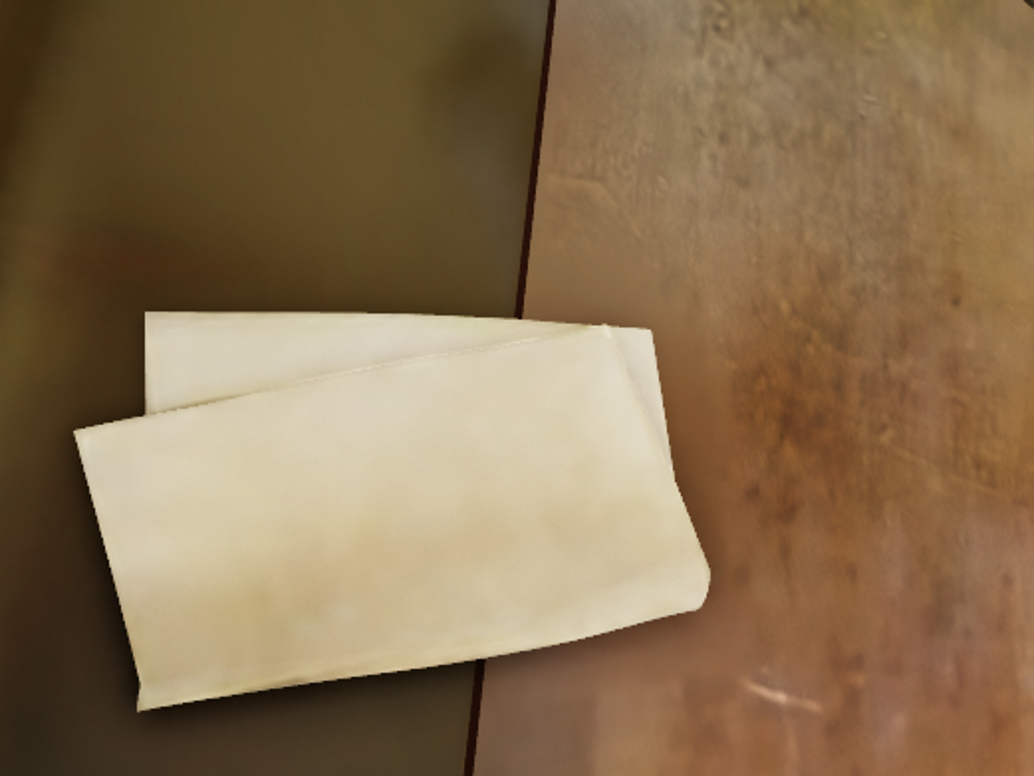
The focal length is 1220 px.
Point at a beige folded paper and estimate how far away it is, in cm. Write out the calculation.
Location: (481, 449)
Opposite edges: (97, 518), (666, 432)
Size in the image = sqrt((666 - 97)^2 + (518 - 432)^2) = 575 px
Real size ≈ 17.4 cm
Distance from the camera = focal length * real size / size in the image = 1220 * 17.4 / 575 = 36.9 cm
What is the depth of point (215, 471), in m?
0.355
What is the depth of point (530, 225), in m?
0.426
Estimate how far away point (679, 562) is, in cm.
37.9
